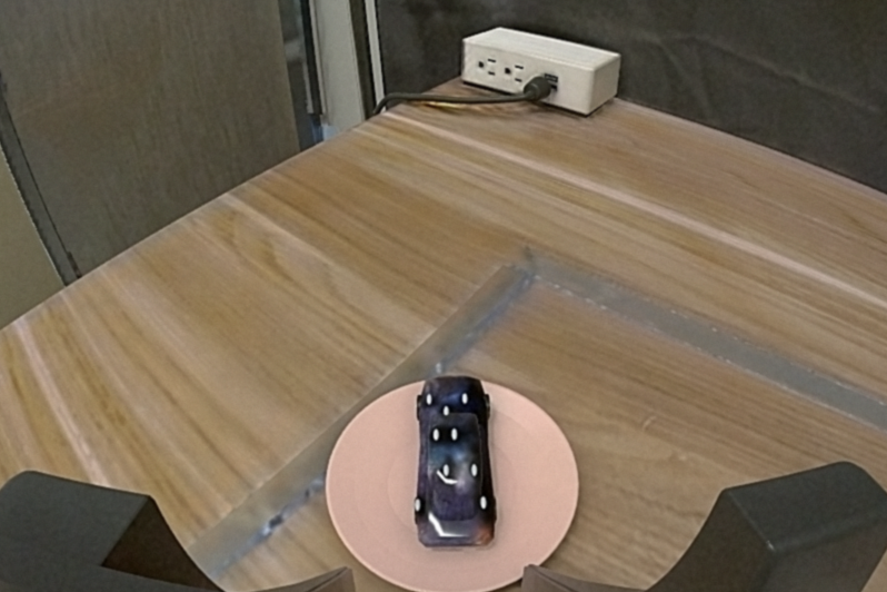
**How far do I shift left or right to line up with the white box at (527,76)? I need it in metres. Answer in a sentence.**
Compared with the fingertips, the white box sits off to the side by 0.086 m right.

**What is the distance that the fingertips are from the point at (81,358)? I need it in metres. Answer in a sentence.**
Right now, the point at (81,358) is 0.228 m from the gripper tips.

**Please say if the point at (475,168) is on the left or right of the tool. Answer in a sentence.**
To bring the tool in line with the point at (475,168), nudge it right.

